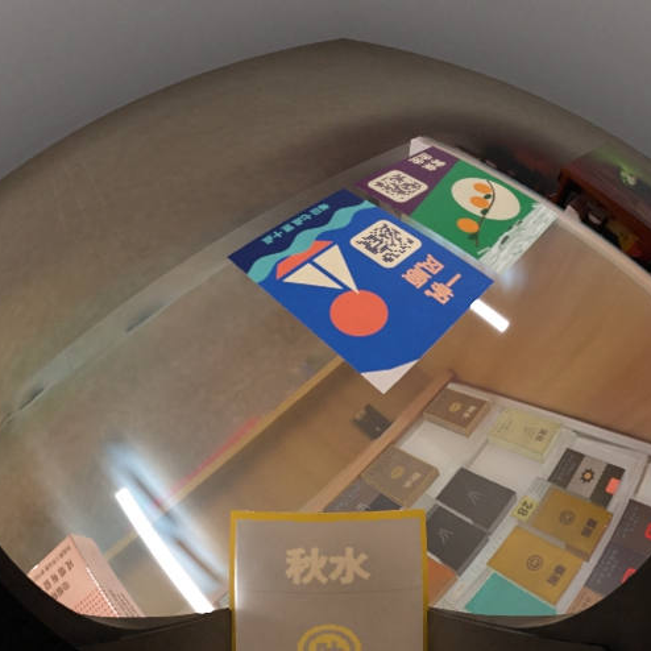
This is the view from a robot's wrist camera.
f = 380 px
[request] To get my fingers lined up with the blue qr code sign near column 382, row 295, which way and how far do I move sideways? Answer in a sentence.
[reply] The side offset from the fingertips to the blue qr code sign near column 382, row 295 works out to 3.4 centimeters to the right.
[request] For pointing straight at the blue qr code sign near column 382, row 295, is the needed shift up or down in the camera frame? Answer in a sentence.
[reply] To aim directly at the blue qr code sign near column 382, row 295, the end effector must shift, in its own camera frame, up.
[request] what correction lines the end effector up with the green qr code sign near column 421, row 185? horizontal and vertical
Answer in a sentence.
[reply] To face the green qr code sign near column 421, row 185 head-on, the hand should translate 8.0 centimeters to the right and 19.9 centimeters up.
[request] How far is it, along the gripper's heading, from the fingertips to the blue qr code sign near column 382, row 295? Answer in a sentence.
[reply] The fingertips would draw even with the blue qr code sign near column 382, row 295 after a forward move of 14.6 centimeters.
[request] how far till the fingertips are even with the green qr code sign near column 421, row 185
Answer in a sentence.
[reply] The approach-axis offset between the TCP and the green qr code sign near column 421, row 185 is 23.0 centimeters.
